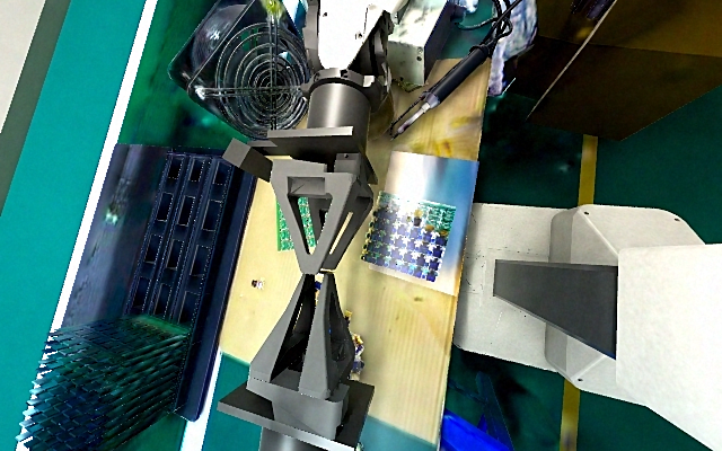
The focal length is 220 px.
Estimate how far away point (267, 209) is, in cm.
39.3
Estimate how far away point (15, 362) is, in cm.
51.9
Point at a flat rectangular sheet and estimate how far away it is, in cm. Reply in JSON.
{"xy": [452, 192], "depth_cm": 31.4}
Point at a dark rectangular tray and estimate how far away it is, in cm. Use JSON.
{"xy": [205, 217], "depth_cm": 38.7}
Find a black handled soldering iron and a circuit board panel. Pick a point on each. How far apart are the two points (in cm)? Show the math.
Black handled soldering iron: pixel (477, 53), depth ≈ 31.0 cm
Circuit board panel: pixel (436, 258), depth ≈ 30.5 cm
Gap in the image plane ≈ 30.0 cm
Depth gap = 31.0 − 30.5 = 0.5 cm
Total distance = √(gap in the image plane² + depth gap²) = √(30.0² + 0.5²) = 30.0 cm
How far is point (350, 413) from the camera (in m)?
0.156
